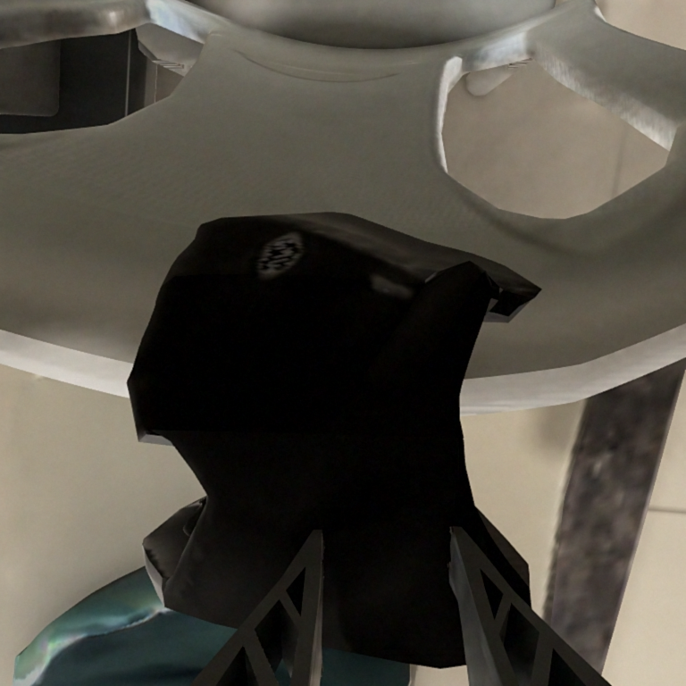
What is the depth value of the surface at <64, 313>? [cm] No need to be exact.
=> 21
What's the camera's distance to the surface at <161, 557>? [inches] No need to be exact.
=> 5
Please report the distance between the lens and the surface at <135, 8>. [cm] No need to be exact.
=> 56
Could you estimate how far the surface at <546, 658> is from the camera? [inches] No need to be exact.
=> 3
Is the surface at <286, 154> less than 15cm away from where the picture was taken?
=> nope
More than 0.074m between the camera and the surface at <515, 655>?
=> yep
